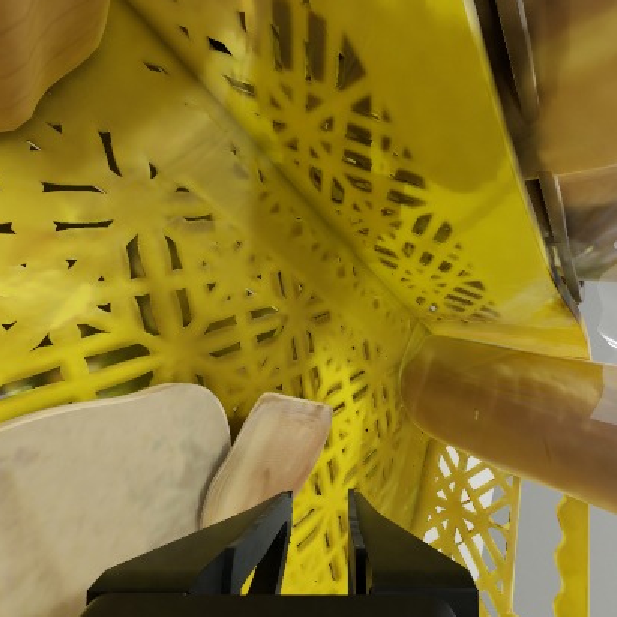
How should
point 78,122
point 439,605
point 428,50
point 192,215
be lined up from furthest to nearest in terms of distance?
point 192,215 → point 78,122 → point 428,50 → point 439,605

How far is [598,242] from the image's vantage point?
0.18 m

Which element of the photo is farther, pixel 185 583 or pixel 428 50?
pixel 428 50

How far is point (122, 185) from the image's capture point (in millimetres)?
171

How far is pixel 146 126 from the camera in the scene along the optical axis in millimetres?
175

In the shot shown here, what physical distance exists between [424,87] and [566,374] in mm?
259

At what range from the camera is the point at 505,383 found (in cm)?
24.9

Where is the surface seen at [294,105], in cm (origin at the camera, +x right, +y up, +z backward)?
(-0.4, 12.7, -17.4)

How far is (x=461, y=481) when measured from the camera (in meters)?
0.34

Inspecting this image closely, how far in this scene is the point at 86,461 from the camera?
0.482ft

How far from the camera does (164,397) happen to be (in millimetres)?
163

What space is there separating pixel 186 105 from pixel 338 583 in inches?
15.61

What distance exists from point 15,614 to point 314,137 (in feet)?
0.84

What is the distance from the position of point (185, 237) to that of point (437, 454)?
38.1 cm

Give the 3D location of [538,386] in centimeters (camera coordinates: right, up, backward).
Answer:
(20.7, -6.5, -23.3)

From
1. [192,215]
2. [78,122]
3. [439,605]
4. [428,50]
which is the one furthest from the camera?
[192,215]

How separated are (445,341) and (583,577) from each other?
0.23 meters

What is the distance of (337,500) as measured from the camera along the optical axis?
10.98 inches

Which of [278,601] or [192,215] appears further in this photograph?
[192,215]

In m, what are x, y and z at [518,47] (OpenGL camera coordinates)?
(0.104, 0.128, -0.116)

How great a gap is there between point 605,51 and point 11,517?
309 mm

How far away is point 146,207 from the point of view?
0.584 ft

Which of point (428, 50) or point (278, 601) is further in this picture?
point (428, 50)
